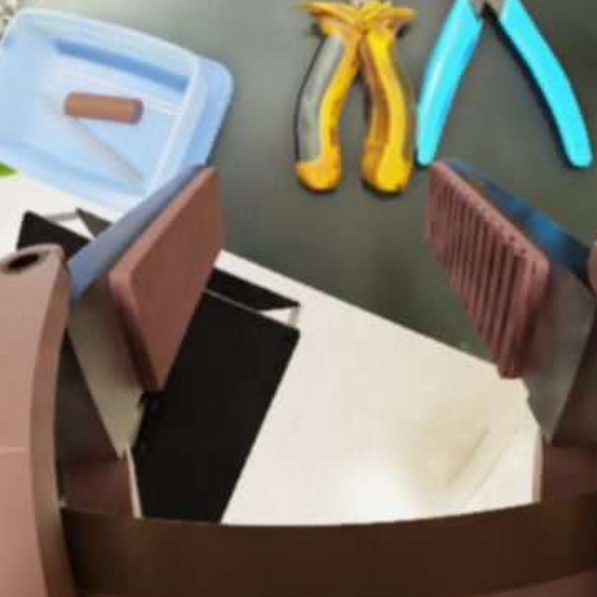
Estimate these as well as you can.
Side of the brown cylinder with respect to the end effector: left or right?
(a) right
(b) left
(b) left

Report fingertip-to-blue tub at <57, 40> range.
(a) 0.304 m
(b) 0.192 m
(b) 0.192 m

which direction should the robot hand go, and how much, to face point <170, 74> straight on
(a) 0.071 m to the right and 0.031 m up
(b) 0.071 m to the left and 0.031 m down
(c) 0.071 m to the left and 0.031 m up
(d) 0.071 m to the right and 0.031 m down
(c) 0.071 m to the left and 0.031 m up

